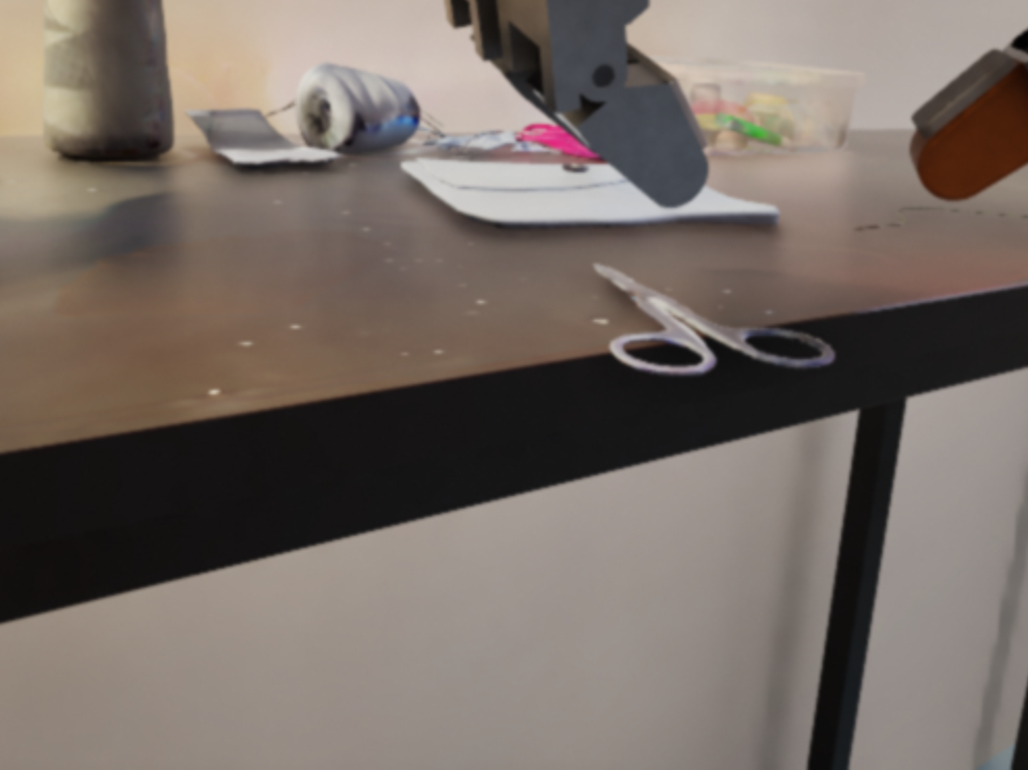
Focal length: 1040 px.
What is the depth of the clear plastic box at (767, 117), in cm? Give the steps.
True size: about 4.3 cm
Opposite edges: (766, 153), (768, 85)
Apparent size = sqrt((768 - 766)^2 + (153 - 85)^2) = 68 px
Distance from the camera = focal length * true size / apparent size = 1040 * 4.3 / 68 = 65.8 cm
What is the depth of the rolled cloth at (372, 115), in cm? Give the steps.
True size: about 4.1 cm
Opposite edges: (365, 151), (381, 75)
Apparent size = sqrt((381 - 365)^2 + (151 - 75)^2) = 78 px
Distance from the camera = focal length * true size / apparent size = 1040 * 4.1 / 78 = 54.7 cm
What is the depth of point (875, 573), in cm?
97.6
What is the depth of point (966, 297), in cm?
34.1
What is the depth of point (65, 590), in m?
0.21
